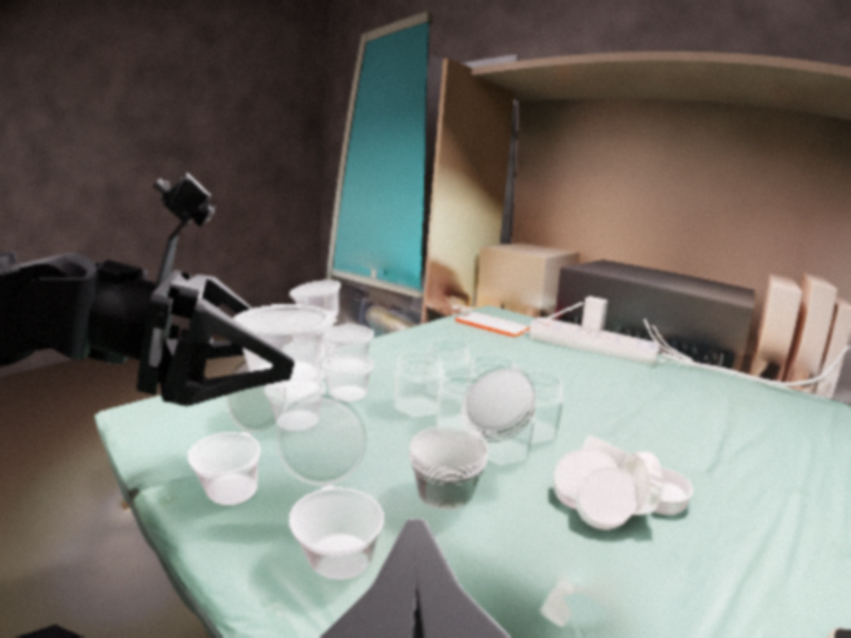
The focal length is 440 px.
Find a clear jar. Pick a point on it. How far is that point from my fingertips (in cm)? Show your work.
Where the fingertips would meet: pixel (415, 536), depth: about 9.9 cm
Clear jar: pixel (416, 402), depth: about 51.7 cm
Forward = object depth - fingertip depth = 51.7 - 9.9 = 41.8 cm
Right of the fingertips: about -0.8 cm
Down from the fingertips: about 4.7 cm
Total distance = sqrt(forward^2 + right^2 + down^2) = sqrt(41.8^2 + (-0.8)^2 + 4.7^2) = 42.1 cm
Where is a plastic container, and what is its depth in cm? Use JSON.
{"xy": [333, 439], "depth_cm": 33.2}
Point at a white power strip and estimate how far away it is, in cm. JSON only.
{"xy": [544, 331], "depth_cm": 80.8}
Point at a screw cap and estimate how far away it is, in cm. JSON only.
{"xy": [602, 495], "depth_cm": 33.8}
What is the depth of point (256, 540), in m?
0.308
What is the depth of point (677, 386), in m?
0.621
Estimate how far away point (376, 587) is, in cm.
6.3
